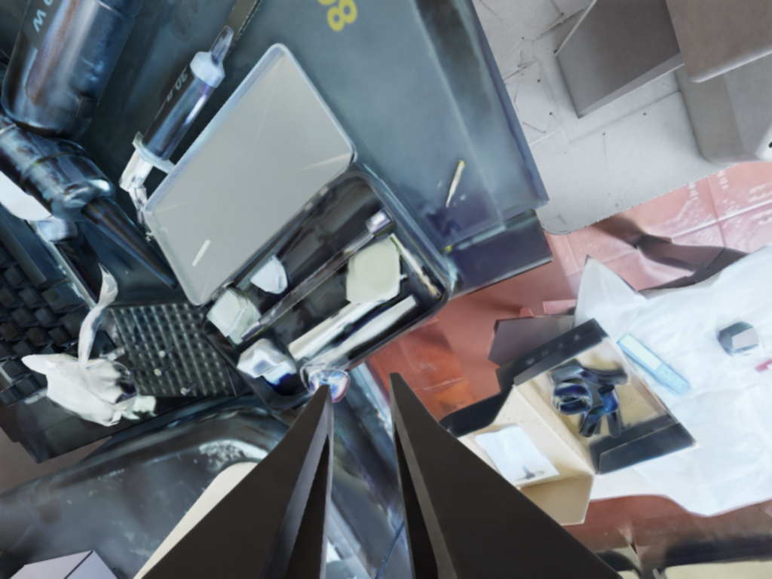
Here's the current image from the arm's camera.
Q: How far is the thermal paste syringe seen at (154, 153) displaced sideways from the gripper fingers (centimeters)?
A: My estimate is 13.5 cm to the left.
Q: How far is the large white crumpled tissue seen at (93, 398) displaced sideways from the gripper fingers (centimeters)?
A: My estimate is 22.4 cm to the left.
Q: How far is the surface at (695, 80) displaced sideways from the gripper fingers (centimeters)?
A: My estimate is 29.1 cm to the right.
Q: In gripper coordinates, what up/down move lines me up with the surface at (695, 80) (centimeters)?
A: The up/down offset of the surface at (695, 80) from the tool axis, in gripper coordinates, is 10.4 cm up.
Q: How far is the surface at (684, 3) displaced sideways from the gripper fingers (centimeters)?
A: My estimate is 26.0 cm to the right.
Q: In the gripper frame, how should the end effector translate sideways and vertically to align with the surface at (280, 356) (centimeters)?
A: Move the gripper 5.6 cm to the left and 6.7 cm down.
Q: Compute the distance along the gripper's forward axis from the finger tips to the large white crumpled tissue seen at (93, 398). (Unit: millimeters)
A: Around 142 mm to go.
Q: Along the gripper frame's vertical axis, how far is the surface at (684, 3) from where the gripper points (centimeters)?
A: Move 15.5 cm up.
